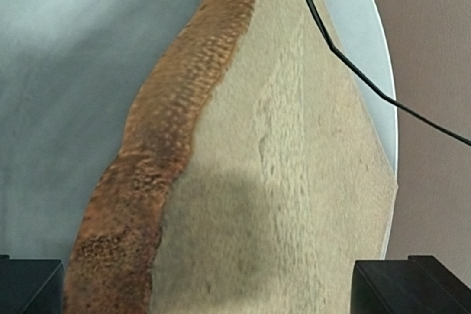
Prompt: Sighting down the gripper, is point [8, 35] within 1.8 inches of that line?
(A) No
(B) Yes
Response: (A)

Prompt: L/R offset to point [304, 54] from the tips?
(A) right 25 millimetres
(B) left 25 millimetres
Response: (A)

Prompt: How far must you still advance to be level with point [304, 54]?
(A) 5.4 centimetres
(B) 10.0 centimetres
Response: (A)

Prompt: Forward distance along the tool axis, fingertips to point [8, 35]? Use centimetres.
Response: 2.0 centimetres

